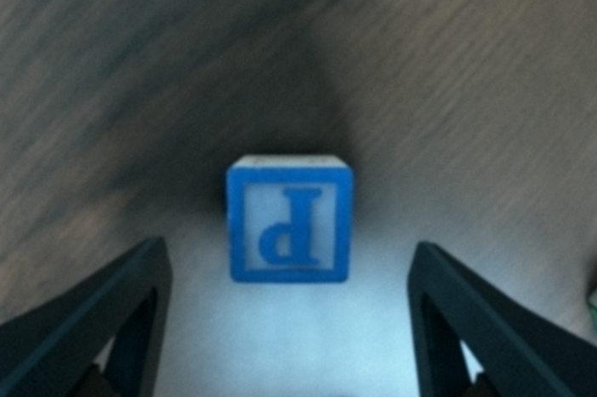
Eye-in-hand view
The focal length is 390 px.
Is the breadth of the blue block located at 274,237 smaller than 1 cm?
No.
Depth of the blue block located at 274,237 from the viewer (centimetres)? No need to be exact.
Roughly 9 cm.
